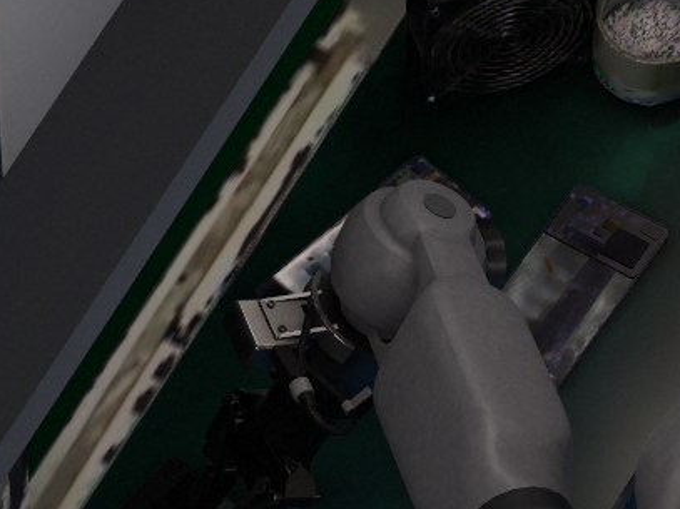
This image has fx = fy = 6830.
How far does the round container at [675, 34] lie from the point of view of this shot? Reply in plain English.

Somewhere near 15.4 feet.

What is the depth value of the black fan at [505, 20]? Reply in plain English.

It's about 15.2 feet away.

How far is the round container at [675, 34] from the black fan at [505, 20]? Reply in plain English.

Roughly 0.4 feet.

